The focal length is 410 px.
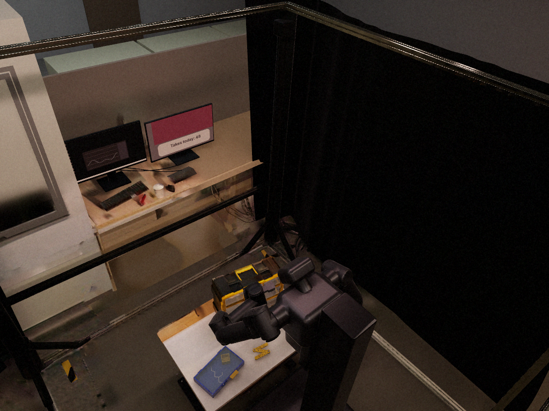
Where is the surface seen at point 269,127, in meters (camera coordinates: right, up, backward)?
(-0.038, 0.661, -3.425)

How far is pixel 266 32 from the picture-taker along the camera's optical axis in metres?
2.88

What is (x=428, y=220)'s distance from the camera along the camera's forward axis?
2659mm

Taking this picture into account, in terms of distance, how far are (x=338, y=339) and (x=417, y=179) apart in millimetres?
1367

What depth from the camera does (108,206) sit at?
9.785 feet

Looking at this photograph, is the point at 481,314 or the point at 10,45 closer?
the point at 10,45

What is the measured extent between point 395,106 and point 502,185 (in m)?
0.75

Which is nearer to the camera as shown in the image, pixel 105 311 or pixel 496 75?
pixel 496 75

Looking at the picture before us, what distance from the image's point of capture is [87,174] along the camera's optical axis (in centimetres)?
300.9

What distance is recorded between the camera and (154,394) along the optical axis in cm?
272.1

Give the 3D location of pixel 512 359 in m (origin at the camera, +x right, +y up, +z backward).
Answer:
(1.483, -0.961, -2.539)

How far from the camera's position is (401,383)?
9.422 feet

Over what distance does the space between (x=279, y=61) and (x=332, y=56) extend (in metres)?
0.37

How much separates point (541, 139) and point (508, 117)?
185mm

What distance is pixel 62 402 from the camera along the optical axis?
2.65 meters

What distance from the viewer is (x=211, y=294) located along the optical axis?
3.36 meters

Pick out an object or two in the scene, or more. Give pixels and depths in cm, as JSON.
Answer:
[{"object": "keyboard", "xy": [138, 186], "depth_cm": 316.4}, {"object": "organiser", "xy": [210, 378], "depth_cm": 215.9}, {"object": "screen", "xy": [112, 143], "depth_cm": 299.8}]

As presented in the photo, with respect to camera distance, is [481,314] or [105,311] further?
[105,311]
